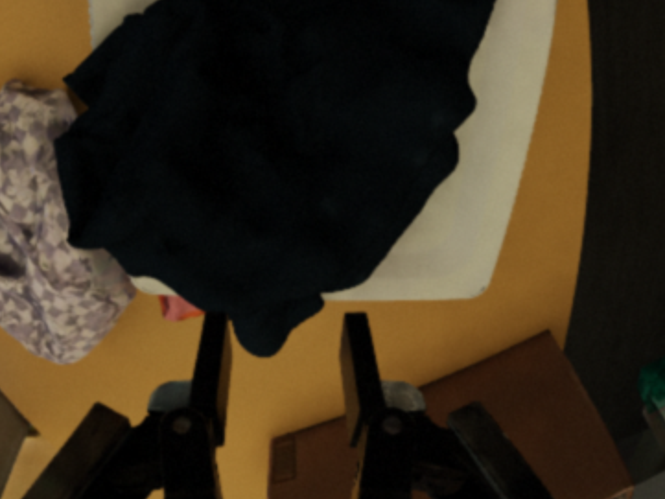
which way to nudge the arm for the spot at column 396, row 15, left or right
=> Right.
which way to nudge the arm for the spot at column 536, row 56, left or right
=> Right.
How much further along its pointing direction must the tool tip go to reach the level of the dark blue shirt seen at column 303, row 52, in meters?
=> About 0.101 meters.
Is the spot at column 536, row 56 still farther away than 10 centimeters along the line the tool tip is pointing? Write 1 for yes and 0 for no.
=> 1
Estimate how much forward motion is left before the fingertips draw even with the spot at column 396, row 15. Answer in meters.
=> About 0.135 meters.
